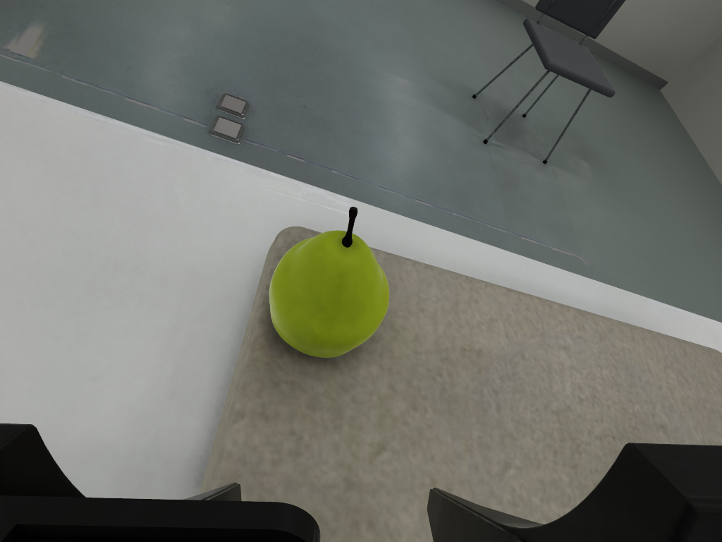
Prompt: What's the 3D distance the green pear seen at <318, 289> to point <713, 431>? Report lengths in centimeters. Round it. Answer in a sentence.
Response: The Euclidean distance from the green pear seen at <318, 289> to point <713, 431> measures 39 cm.

Prompt: What's the 3D distance point <430, 335> to point <120, 62>? Report lengths in centimeters. Round it. Tell me briefly.
Response: The Euclidean distance from point <430, 335> to point <120, 62> measures 166 cm.

Prompt: What's the 3D distance point <382, 495> to point <707, 357>? Report lengths in centimeters. Round it. Tell me briefly.
Response: The Euclidean distance from point <382, 495> to point <707, 357> measures 40 cm.

Prompt: What's the 3D distance point <684, 423> to point <256, 500>? Report lengths in centimeters. Round it. Tell me briefly.
Response: The Euclidean distance from point <684, 423> to point <256, 500> measures 36 cm.

Prompt: Estimate the camera's range to point <707, 357>. Report lengths in centimeters. Round it. Tell me briefly.
Response: The range from the camera to point <707, 357> is 38 cm.

Prompt: What's the camera's distance to the green pear seen at <318, 289>? Report lengths in centimeters. Round it. Answer in a sentence.
Response: The picture puts the green pear seen at <318, 289> at a depth of 18 cm.

